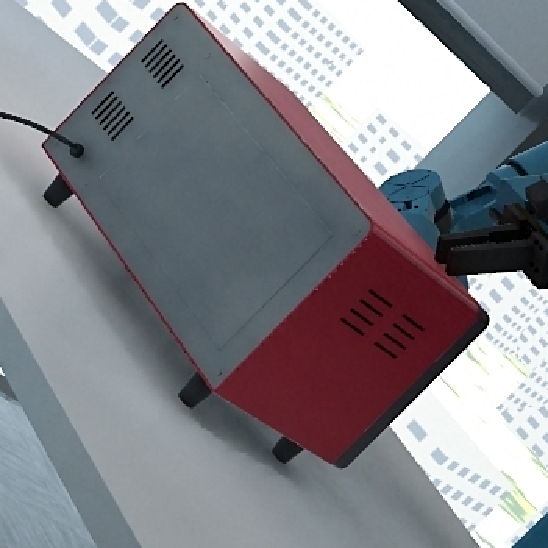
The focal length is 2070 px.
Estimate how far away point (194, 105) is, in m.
1.662
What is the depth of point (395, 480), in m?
1.949
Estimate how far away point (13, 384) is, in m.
1.351
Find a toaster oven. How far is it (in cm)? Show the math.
Position in the image: (227, 150)
Edge pixels: (95, 86), (392, 421)
Span in pixels = sqrt((392 - 95)^2 + (421 - 86)^2) = 448 px
Physical span: about 37.5 cm
Distance from the camera = focal length * physical span / span in pixels = 2070 * 37.5 / 448 = 173.3 cm
